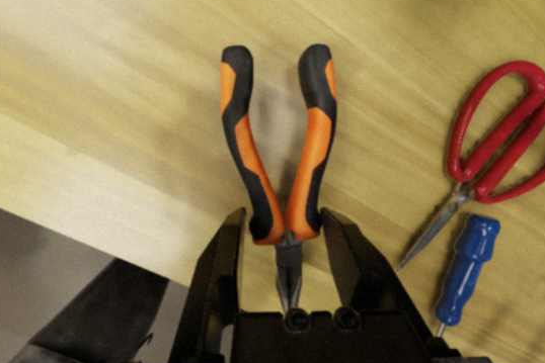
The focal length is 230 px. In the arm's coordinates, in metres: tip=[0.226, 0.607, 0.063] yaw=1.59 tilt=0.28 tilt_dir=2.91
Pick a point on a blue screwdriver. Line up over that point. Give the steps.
Blue screwdriver: at (469, 246)
Spot straight below the gripper: (277, 194)
Error right in the image ≈ 0.137 m
Error up in the image ≈ -0.035 m
Image right, in the arm's axes = (cos(yaw), sin(yaw)) = (cos(1.59), sin(1.59)) = (-0.019, 1.000)
Image up, in the arm's axes = (-sin(yaw), cos(yaw)) = (-1.000, -0.019)
Move = error right × image right + error up × image up = 0.137 × (-0.019, 1.000) + (-0.035) × (-1.000, -0.019) = (0.032, 0.138) m
Goal = tip + move = (0.226, 0.607) + (0.032, 0.138) = (0.258, 0.745) m
Distance to move = √(0.032² + 0.138²) = 0.142 m
Lined up before the move (within 0.02 m)? 0.142 ≥ 0.02, so no
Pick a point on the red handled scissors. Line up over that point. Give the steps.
Red handled scissors: at (493, 141)
Spot straight below the gripper: (277, 194)
Error right in the image ≈ 0.145 m
Error up in the image ≈ 0.038 m
Image right, in the arm's axes = (cos(yaw), sin(yaw)) = (cos(1.59), sin(1.59)) = (-0.019, 1.000)
Image up, in the arm's axes = (-sin(yaw), cos(yaw)) = (-1.000, -0.019)
Move = error right × image right + error up × image up = 0.145 × (-0.019, 1.000) + 0.038 × (-1.000, -0.019) = (-0.041, 0.144) m
Goal = tip + move = (0.226, 0.607) + (-0.041, 0.144) = (0.185, 0.751) m
Distance to move = √((-0.041)² + 0.144²) = 0.150 m
Lined up before the move (within 0.02 m)? 0.150 ≥ 0.02, so no
